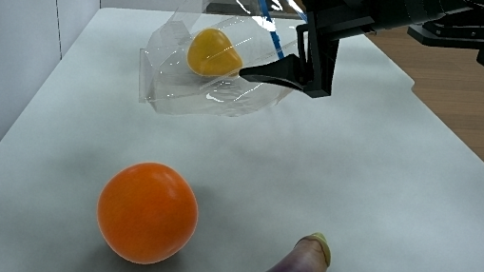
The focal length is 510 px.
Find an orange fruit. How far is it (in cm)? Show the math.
Pixel: (152, 229)
Opposite edges: (111, 248), (182, 177)
Size in the image = sqrt((182 - 111)^2 + (248 - 177)^2) = 100 px
Physical size ≈ 7.5 cm
Distance = focal length * physical size / size in the image = 510 * 7.5 / 100 = 38.2 cm
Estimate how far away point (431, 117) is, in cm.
72.9
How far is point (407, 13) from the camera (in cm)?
42.3
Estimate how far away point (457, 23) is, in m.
0.935
